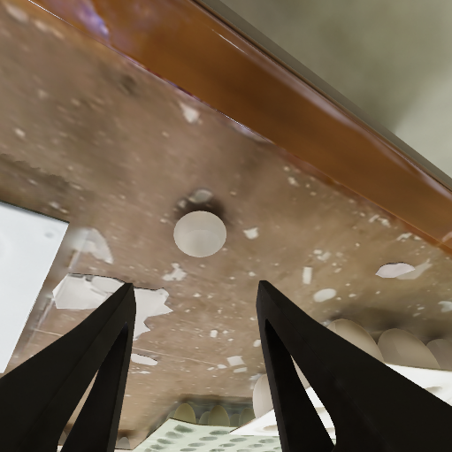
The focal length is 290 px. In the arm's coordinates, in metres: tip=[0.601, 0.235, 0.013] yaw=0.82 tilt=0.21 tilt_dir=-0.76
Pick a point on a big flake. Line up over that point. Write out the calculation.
Big flake: at (76, 292)
Where the gripper would land: (196, 250)
Error right in the image ≈ -0.073 m
Error up in the image ≈ -0.054 m
Image right, in the arm's axes = (cos(yaw), sin(yaw)) = (cos(0.82), sin(0.82)) = (0.682, 0.731)
Image up, in the arm's axes = (-sin(yaw), cos(yaw)) = (-0.731, 0.682)
Move = error right × image right + error up × image up = -0.073 × (0.682, 0.731) + (-0.054) × (-0.731, 0.682) = (-0.010, -0.090) m
New position = tip + move = (0.601, 0.235) + (-0.010, -0.090) = (0.591, 0.145) m
Distance to move = √((-0.010)² + (-0.090)²) = 0.091 m
Lined up before moving (within 0.02 m)? 0.091 ≥ 0.02, so no
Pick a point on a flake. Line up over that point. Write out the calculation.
Flake: at (397, 270)
Where the gripper would land: (196, 250)
Error right in the image ≈ 0.125 m
Error up in the image ≈ -0.038 m
Image right, in the arm's axes = (cos(yaw), sin(yaw)) = (cos(0.82), sin(0.82)) = (0.682, 0.731)
Image up, in the arm's axes = (-sin(yaw), cos(yaw)) = (-0.731, 0.682)
Move = error right × image right + error up × image up = 0.125 × (0.682, 0.731) + (-0.038) × (-0.731, 0.682) = (0.113, 0.065) m
New position = tip + move = (0.601, 0.235) + (0.113, 0.065) = (0.714, 0.300) m
Distance to move = √(0.113² + 0.065²) = 0.130 m
Lined up before moving (within 0.02 m)? 0.130 ≥ 0.02, so no
